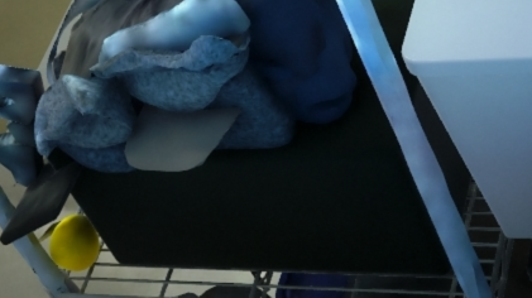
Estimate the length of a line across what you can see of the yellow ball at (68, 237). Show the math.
Actual size ≈ 6.2 cm
Edges: (57, 222), (89, 266)
Apparent size = √((89 - 57)² + (266 - 222)²) = 54 px
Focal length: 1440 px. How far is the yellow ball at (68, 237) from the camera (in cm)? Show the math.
Distance from the camera = focal length × actual size / apparent size = 1440 × 6.2 / 54 = 165.3 cm
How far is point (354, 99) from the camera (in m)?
1.401
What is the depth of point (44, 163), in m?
1.570
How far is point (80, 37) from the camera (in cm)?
152.3
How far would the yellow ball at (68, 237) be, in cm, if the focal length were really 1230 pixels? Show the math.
Distance from the camera = focal length × actual size / apparent size = 1230 × 6.2 / 54 = 141.2 cm
